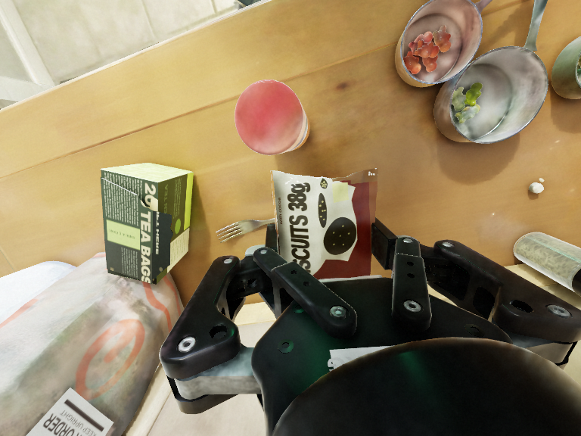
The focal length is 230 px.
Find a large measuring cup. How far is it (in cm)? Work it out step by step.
Position in the image: (514, 98)
Edges: (483, 54), (537, 113)
Size in pixels = sqrt((537 - 483)**2 + (113 - 54)**2) = 80 px
Actual size ~ 7.8 cm
Distance from the camera = focal length * actual size / size in pixels = 230 * 7.8 / 80 = 22.4 cm
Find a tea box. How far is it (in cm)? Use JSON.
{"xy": [143, 216], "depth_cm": 25.7}
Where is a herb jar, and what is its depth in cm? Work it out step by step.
Position in the image: (533, 253)
Edges: (541, 272), (560, 240)
Size in pixels = sqrt((560 - 541)**2 + (272 - 240)**2) = 37 px
Actual size ~ 4.3 cm
Distance from the camera = focal length * actual size / size in pixels = 230 * 4.3 / 37 = 26.7 cm
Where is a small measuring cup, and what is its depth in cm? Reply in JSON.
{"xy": [563, 88], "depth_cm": 23.5}
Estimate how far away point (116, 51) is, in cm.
110.5
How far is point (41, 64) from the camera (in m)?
1.148
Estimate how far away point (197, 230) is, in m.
0.352
